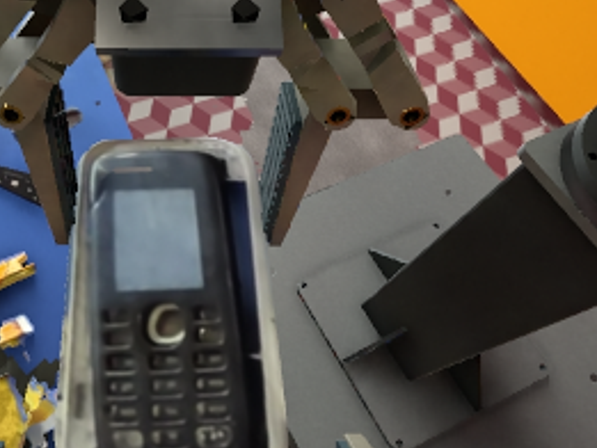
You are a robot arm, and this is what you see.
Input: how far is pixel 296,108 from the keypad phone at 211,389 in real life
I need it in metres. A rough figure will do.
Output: 0.08 metres
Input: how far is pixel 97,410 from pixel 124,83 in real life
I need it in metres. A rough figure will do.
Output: 0.10 metres
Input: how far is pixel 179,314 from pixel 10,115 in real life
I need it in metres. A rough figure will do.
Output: 0.08 metres
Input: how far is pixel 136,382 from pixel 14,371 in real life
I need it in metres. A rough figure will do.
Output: 0.13 metres
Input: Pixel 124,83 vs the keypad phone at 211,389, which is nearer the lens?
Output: Pixel 124,83
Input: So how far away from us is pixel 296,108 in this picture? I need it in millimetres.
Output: 154 millimetres
